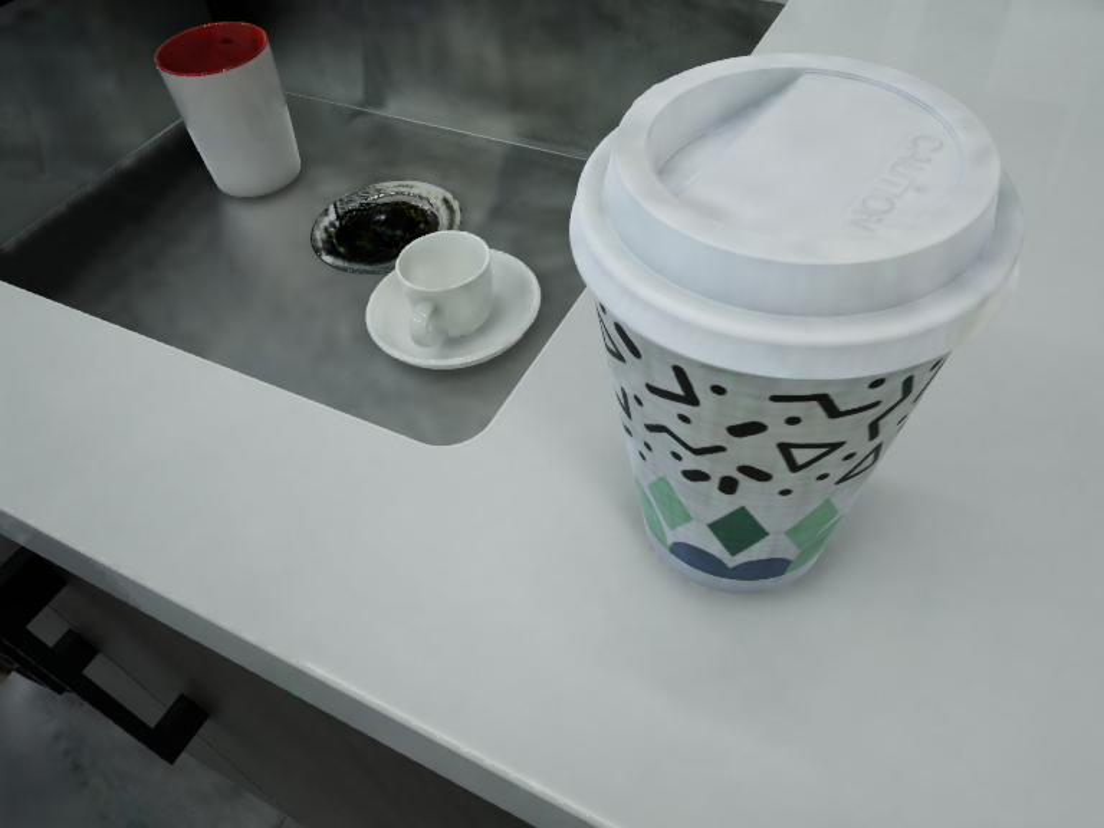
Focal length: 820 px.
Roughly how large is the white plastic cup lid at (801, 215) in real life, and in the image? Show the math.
Real size ≈ 8.6 cm
Endpoints: (578, 188), (1023, 243)
Size in the image = √((1023 − 578)² + (243 − 188)²) = 448 px
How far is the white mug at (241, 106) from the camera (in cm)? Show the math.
Real size ≈ 8.0 cm
Endpoints: (185, 124), (283, 94)
Size in the image = √((283 − 185)² + (124 − 94)²) = 102 px
Depth = focal length × real size / size in the image = 820 × 8.0 / 102 = 64.3 cm
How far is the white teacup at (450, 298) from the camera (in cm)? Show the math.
Real size ≈ 7.3 cm
Endpoints: (436, 233), (459, 337)
Size in the image = √((459 − 436)² + (337 − 233)²) = 107 px
Depth = focal length × real size / size in the image = 820 × 7.3 / 107 = 55.9 cm
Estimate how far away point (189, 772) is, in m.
1.077
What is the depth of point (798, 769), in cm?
20.8
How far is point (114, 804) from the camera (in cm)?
105.7
